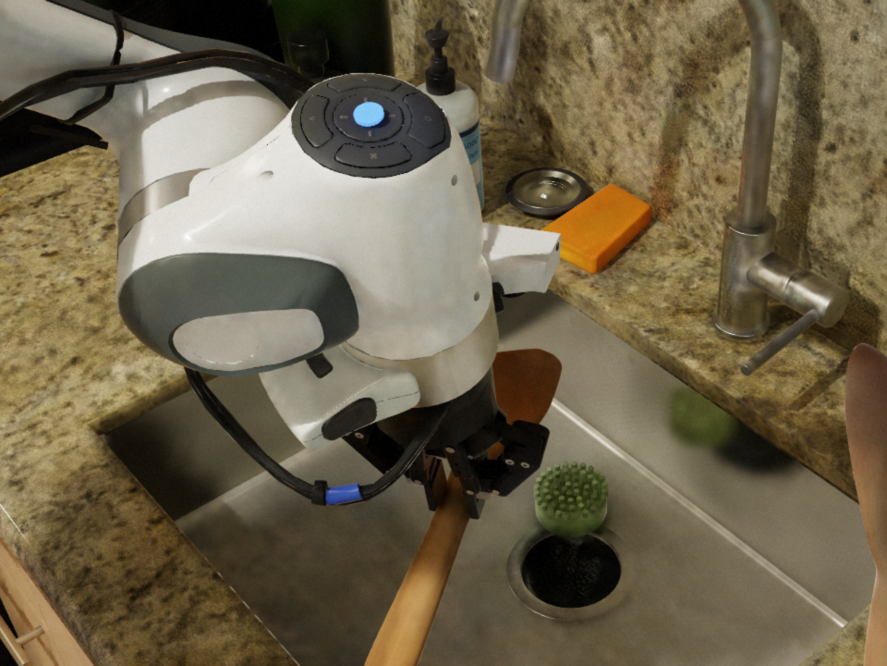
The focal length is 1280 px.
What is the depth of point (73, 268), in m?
1.15
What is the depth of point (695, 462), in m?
1.10
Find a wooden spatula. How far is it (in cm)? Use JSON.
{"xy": [430, 577], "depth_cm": 80.9}
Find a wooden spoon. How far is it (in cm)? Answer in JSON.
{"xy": [883, 482], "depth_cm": 49.2}
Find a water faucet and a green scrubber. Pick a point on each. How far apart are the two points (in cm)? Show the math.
Water faucet: at (748, 245), depth ≈ 101.1 cm
Green scrubber: at (580, 505), depth ≈ 109.5 cm
Difference across the image ≈ 25.4 cm
Depth difference = 109.5 − 101.1 = 8.4 cm
Distance = √(difference across the image² + depth difference²) = √(25.4² + 8.4²) = 26.8 cm
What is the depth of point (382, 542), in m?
1.11
